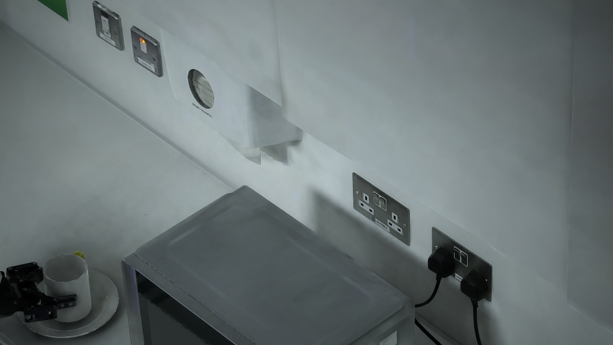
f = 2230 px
Query: Which object lies further away from the lens, point column 420, row 32 or the white mug at column 55, row 272? Answer in a sentence.
Result: Looking at point column 420, row 32 and the white mug at column 55, row 272, the one further back is the white mug at column 55, row 272.
Query: Which object lies further away from the lens, point column 268, row 270 or point column 603, row 1? Answer in a sentence.
Result: Looking at point column 268, row 270 and point column 603, row 1, the one further back is point column 268, row 270.
Query: Which object lies further away from the lens, point column 343, row 289 or point column 421, row 100? Answer in a sentence.
Result: Looking at point column 343, row 289 and point column 421, row 100, the one further back is point column 343, row 289.
Query: Which object lies further away from the lens, point column 315, row 255 or point column 528, row 79? Answer in a sentence.
Result: Looking at point column 315, row 255 and point column 528, row 79, the one further back is point column 315, row 255.
Query: In three-dimensional space, how far apart are point column 420, row 32 and the white mug at column 55, row 272? Answer in a sentence.
Result: From point column 420, row 32 to the white mug at column 55, row 272 it is 1.21 m.
Query: What is the true 3D distance from point column 528, row 79 to point column 421, row 100? Answer in a sentence.
Result: The real-world distance between point column 528, row 79 and point column 421, row 100 is approximately 0.25 m.
Query: dist point column 268, row 270 to point column 603, row 1? Answer in a sentence.
Result: distance from point column 268, row 270 to point column 603, row 1 is roughly 1.19 m
Query: What's the distance between point column 315, row 255 and point column 343, row 289? Answer in a sentence.
Result: The straight-line distance between point column 315, row 255 and point column 343, row 289 is 0.10 m.
